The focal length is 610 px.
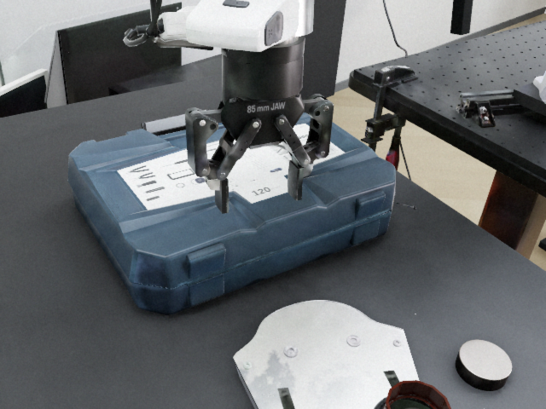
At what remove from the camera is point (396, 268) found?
0.776 m

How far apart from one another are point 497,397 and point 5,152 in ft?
2.519

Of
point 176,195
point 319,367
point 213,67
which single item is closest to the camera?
point 319,367

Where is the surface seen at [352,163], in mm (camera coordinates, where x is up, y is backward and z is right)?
(55, -808, 106)

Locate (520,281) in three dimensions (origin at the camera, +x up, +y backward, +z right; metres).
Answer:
(-0.098, -0.773, 0.316)

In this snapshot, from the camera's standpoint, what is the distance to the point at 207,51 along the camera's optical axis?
7.431 ft

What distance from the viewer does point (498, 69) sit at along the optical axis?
1.123 meters

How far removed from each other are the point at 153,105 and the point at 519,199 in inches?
25.41

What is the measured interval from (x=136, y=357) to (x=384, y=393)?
10.00 inches

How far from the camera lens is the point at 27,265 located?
0.732 metres

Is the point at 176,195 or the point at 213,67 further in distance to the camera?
the point at 213,67

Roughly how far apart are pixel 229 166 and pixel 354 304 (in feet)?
0.833

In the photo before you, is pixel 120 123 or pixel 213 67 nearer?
pixel 120 123

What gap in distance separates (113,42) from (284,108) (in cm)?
141.3

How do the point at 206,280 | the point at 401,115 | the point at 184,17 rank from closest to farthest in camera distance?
the point at 184,17 → the point at 206,280 → the point at 401,115

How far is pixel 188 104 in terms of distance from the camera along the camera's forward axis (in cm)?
111.4

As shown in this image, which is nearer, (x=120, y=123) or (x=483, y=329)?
(x=483, y=329)

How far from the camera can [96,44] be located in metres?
1.794

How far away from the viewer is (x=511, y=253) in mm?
819

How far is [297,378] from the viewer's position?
0.595 m

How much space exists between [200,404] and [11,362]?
199 mm

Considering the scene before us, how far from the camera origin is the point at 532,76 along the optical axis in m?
1.108

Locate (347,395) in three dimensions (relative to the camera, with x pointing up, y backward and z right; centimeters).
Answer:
(-18.4, -58.2, 7.2)
